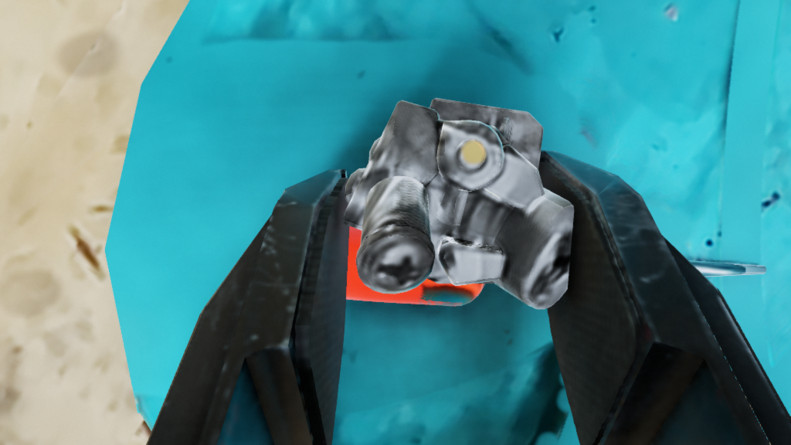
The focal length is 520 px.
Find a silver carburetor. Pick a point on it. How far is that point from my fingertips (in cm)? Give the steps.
Where the fingertips would meet: at (437, 173), depth ≈ 10.3 cm
Silver carburetor: at (453, 210), depth ≈ 8.1 cm
Forward = object depth - fingertip depth = 8.1 - 10.3 = -2.2 cm
Right of the fingertips ≈ 0.1 cm
Down from the fingertips ≈ 0.8 cm
Distance = √(forward² + right² + down²) = √((-2.2)² + 0.1² + 0.8²) = 2.3 cm
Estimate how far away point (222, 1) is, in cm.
14.2
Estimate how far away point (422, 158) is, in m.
0.08
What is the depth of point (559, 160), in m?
0.09
